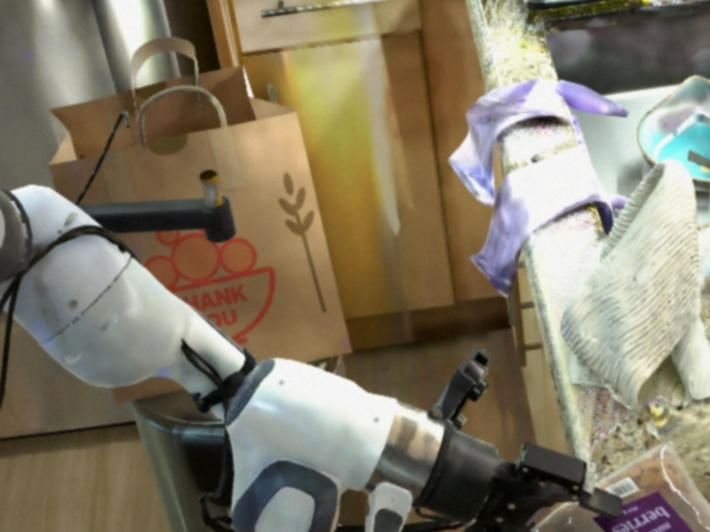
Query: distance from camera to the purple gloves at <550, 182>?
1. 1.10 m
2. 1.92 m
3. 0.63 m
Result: 2
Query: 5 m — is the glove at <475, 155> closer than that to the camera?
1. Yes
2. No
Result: 1
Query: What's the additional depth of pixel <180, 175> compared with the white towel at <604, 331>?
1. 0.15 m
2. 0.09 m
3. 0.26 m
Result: 3
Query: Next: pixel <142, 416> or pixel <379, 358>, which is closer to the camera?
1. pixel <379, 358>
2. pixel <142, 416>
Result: 2
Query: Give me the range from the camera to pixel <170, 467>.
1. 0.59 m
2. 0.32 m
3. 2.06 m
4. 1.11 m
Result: 3
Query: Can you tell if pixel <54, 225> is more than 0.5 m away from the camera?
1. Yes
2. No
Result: 1
